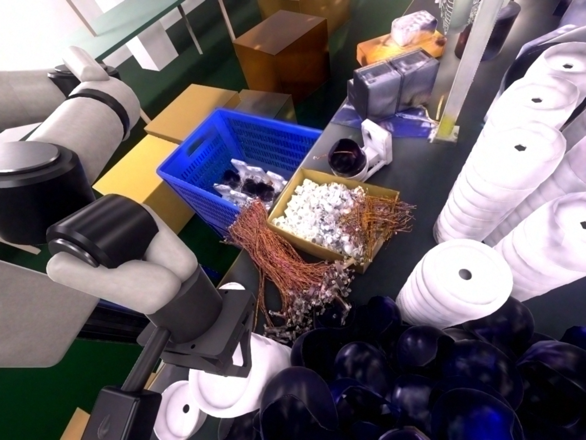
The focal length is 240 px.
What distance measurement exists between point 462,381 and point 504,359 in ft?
0.256

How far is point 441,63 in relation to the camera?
1.018m

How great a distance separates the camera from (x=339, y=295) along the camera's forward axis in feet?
1.775

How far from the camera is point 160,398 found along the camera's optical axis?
17.4 cm

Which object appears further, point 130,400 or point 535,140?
point 535,140

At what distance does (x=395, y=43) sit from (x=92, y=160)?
124.3 centimetres

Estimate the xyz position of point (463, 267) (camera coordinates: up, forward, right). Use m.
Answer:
(-0.066, 0.342, 0.238)

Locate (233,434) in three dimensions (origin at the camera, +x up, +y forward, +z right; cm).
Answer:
(-44.7, 51.1, -12.5)

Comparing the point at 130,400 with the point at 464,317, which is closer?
the point at 130,400

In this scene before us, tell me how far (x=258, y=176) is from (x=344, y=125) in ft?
2.032

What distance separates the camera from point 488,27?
1.792 feet

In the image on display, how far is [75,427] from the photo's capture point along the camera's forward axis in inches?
38.17

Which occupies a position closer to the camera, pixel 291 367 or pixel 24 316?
pixel 291 367

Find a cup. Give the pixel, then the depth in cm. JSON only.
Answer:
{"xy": [448, 254], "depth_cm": 35.4}

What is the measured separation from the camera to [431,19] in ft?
3.161

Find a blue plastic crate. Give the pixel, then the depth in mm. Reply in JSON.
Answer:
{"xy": [219, 212], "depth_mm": 1116}

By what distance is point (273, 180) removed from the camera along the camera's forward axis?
1.333 meters

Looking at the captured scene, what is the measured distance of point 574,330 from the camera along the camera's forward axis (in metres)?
0.409

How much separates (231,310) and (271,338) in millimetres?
418
